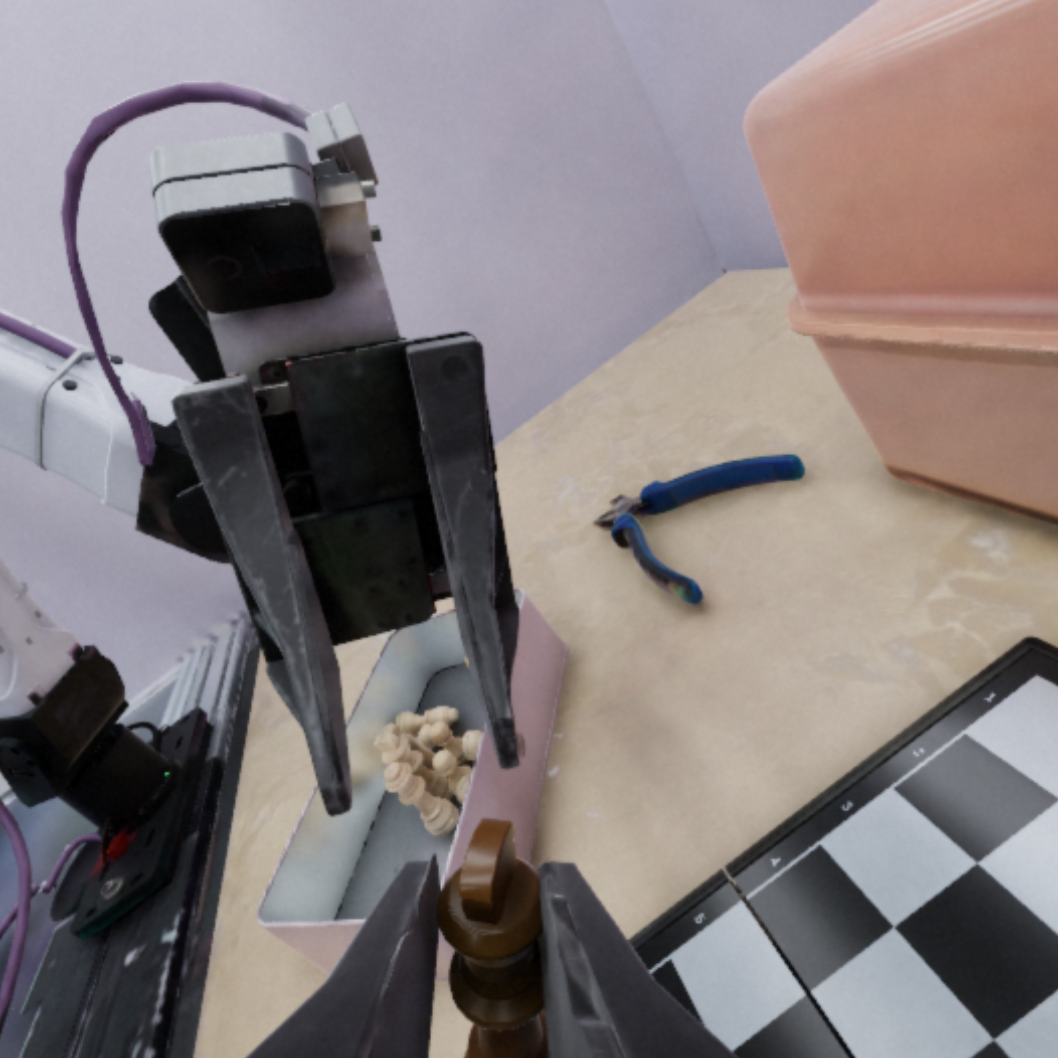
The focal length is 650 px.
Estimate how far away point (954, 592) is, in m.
0.287
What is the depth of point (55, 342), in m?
0.306
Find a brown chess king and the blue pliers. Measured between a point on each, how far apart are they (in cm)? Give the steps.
Brown chess king: at (501, 894), depth ≈ 9.2 cm
Blue pliers: at (654, 503), depth ≈ 45.8 cm
Offset in the image plane ≈ 12.2 cm
Depth offset = 45.8 - 9.2 = 36.6 cm
Distance = √(offset in the image plane² + depth offset²) = √(12.2² + 36.6²) = 38.6 cm
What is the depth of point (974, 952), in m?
0.179
